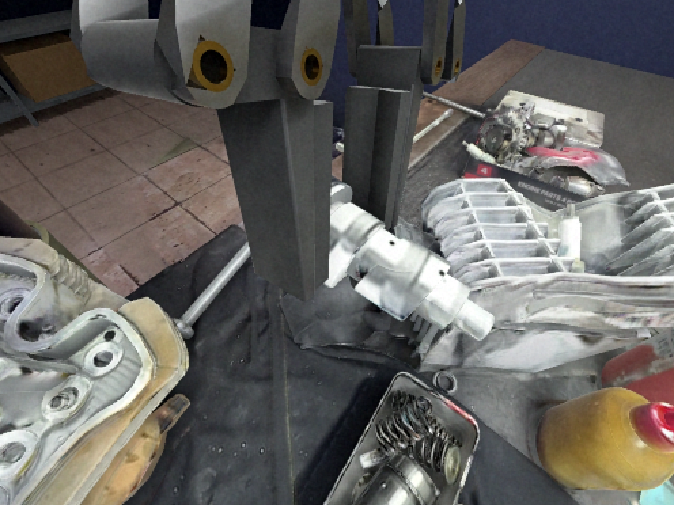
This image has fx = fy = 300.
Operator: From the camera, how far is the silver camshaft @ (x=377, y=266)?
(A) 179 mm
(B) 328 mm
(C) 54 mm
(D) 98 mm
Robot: (D) 98 mm
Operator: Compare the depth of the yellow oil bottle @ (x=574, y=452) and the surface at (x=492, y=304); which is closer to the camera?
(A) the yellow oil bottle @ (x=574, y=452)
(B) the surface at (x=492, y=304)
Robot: (B) the surface at (x=492, y=304)
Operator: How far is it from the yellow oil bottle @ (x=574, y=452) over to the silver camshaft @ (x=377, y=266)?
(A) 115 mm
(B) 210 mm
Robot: (B) 210 mm
